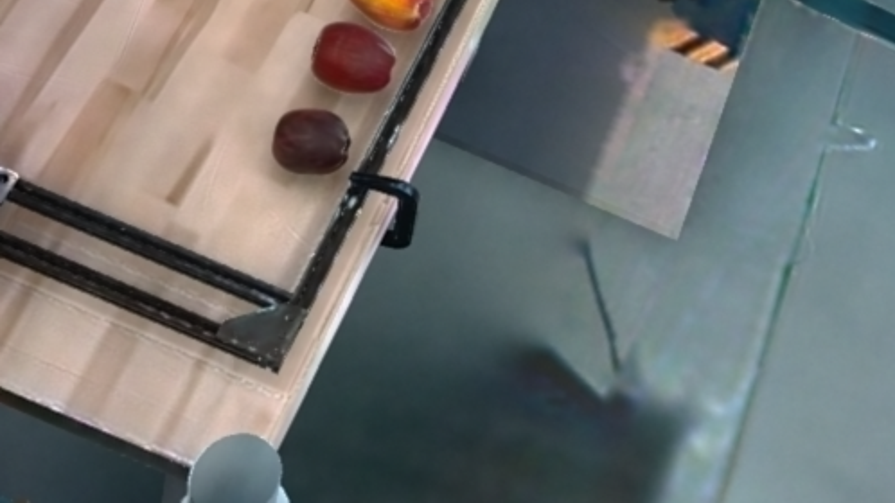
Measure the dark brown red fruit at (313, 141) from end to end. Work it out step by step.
Actual span ≈ 8.0 cm
Endpoints: (271, 141), (351, 141)
Span in the image = 351 − 271 = 80 px
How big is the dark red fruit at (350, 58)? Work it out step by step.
Actual span ≈ 8.5 cm
Endpoints: (312, 47), (391, 70)
Span in the image = √((391 − 312)² + (70 − 47)²) = 82 px
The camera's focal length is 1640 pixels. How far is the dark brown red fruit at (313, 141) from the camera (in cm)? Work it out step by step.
Depth = focal length × actual span ÷ span in the image = 1640 × 8.0 ÷ 80 = 164.0 cm
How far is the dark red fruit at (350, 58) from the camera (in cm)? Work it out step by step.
Depth = focal length × actual span ÷ span in the image = 1640 × 8.5 ÷ 82 = 170.0 cm
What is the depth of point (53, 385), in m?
1.459
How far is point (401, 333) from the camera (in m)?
2.512
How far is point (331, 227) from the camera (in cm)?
159.4
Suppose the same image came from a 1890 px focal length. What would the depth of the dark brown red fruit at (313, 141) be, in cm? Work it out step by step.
Depth = focal length × actual span ÷ span in the image = 1890 × 8.0 ÷ 80 = 189.0 cm
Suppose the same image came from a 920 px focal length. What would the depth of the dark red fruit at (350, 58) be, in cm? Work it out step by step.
Depth = focal length × actual span ÷ span in the image = 920 × 8.5 ÷ 82 = 95.4 cm
